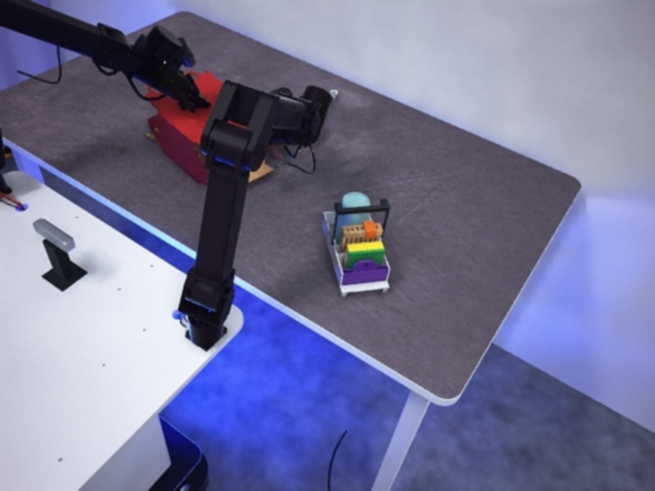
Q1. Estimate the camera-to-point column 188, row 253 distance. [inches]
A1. 47.0 inches

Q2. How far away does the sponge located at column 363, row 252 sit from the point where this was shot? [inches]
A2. 42.7 inches

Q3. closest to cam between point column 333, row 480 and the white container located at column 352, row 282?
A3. the white container located at column 352, row 282

